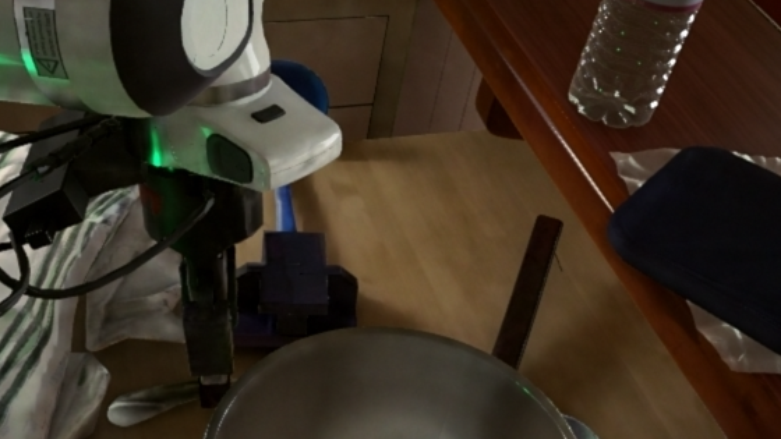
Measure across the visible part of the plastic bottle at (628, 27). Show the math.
Physical span ≈ 6.2 cm
Edges: (597, 14), (680, 50)
Span in the image = √((680 - 597)² + (50 - 14)²) = 90 px
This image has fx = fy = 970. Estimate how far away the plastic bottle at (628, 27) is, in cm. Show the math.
Depth = focal length × physical span / span in the image = 970 × 6.2 / 90 = 66.8 cm
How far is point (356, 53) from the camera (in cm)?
135.5
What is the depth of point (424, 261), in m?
0.822
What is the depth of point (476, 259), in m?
0.832
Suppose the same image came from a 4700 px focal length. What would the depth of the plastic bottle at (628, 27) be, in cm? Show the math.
Depth = focal length × physical span / span in the image = 4700 × 6.2 / 90 = 323.8 cm
